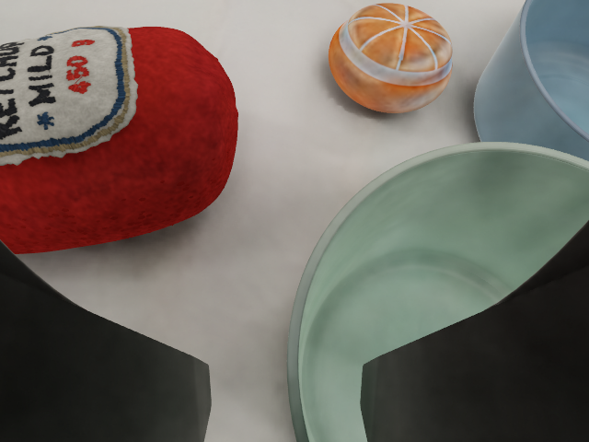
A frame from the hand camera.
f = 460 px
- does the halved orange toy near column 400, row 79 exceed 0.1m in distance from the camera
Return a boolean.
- True
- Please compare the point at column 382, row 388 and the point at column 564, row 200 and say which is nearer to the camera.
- The point at column 382, row 388
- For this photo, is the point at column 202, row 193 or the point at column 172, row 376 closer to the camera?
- The point at column 172, row 376
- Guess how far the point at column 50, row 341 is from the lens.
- About 0.038m
